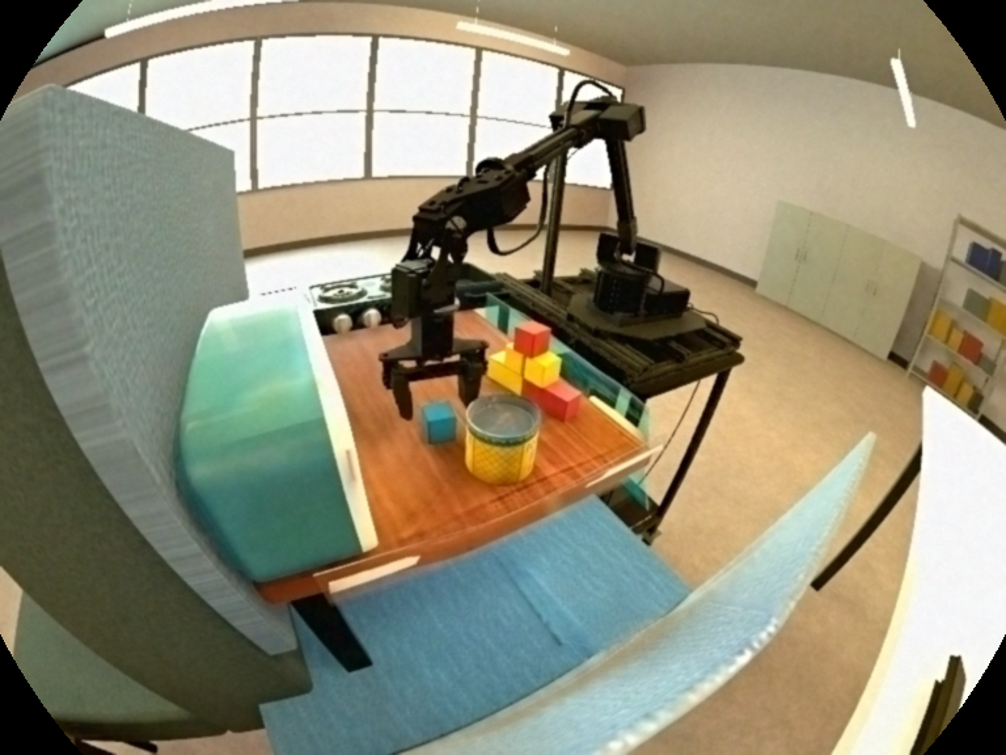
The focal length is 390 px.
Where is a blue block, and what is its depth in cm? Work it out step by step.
Pixel: (442, 420)
Endpoints: (435, 402), (442, 441)
Size in pixels = √((442 − 435)² + (441 − 402)²) = 40 px
Physical size ≈ 4.0 cm
Distance = focal length × physical size / size in pixels = 390 × 4.0 / 40 = 39.0 cm
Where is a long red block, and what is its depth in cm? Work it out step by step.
Pixel: (569, 401)
Endpoints: (525, 380), (577, 410)
Size in pixels = √((577 − 525)² + (410 − 380)²) = 60 px
Physical size ≈ 6.9 cm
Distance = focal length × physical size / size in pixels = 390 × 6.9 / 60 = 44.9 cm
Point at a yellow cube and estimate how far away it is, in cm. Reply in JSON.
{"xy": [549, 363], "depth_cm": 41.7}
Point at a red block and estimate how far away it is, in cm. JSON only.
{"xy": [535, 336], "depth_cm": 40.9}
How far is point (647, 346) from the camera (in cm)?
69.4
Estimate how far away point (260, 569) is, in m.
0.19
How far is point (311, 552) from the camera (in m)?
0.21
